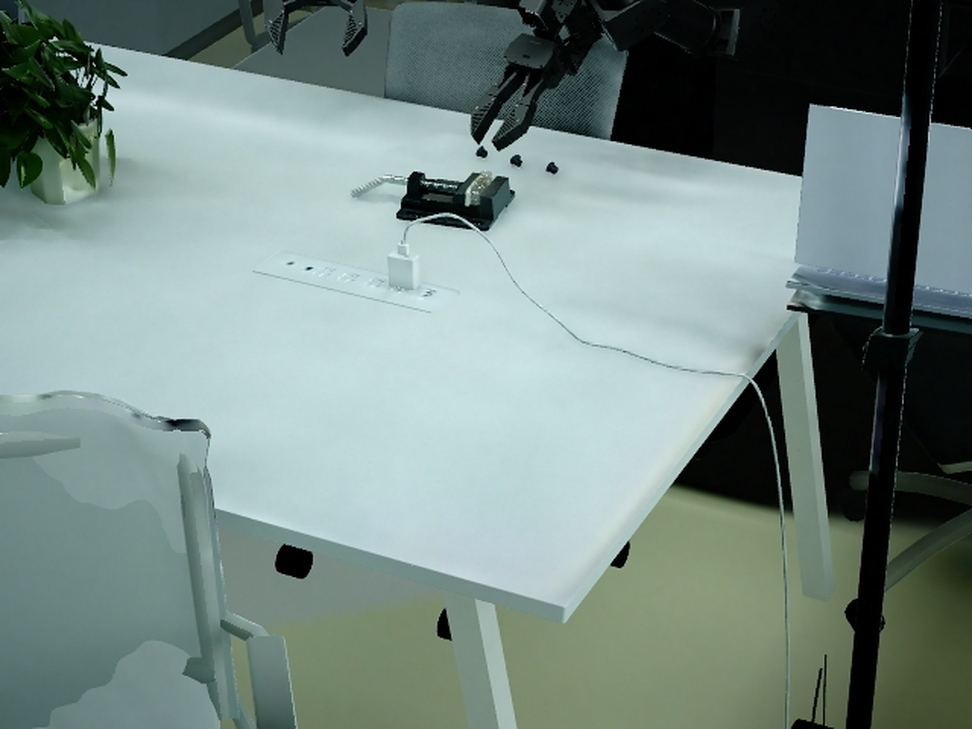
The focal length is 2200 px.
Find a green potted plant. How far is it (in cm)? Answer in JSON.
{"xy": [70, 155], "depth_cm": 328.5}
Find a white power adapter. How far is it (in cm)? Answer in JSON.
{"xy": [400, 268], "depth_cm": 314.6}
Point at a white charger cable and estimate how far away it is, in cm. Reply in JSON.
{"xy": [403, 248], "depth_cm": 313.5}
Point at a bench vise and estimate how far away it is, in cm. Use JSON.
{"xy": [491, 204], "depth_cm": 332.7}
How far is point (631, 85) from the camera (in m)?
4.066
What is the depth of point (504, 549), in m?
2.605
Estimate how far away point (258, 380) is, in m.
2.955
